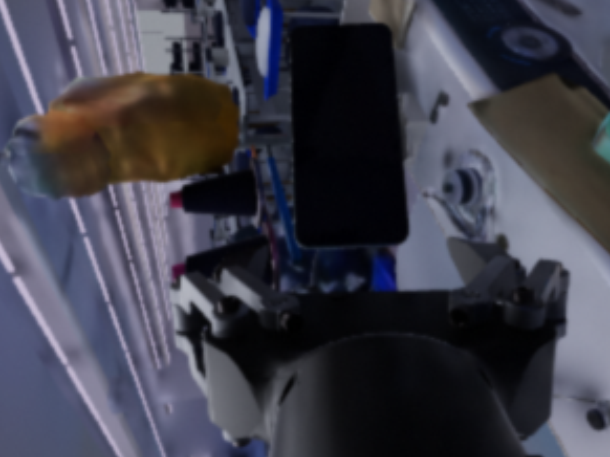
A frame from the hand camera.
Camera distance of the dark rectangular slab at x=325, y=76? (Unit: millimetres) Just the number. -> 312
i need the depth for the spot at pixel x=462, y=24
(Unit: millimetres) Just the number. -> 287
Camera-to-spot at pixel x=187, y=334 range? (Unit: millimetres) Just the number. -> 165
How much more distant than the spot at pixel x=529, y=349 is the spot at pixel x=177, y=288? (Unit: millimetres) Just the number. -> 50
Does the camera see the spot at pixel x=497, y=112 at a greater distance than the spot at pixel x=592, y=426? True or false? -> True.
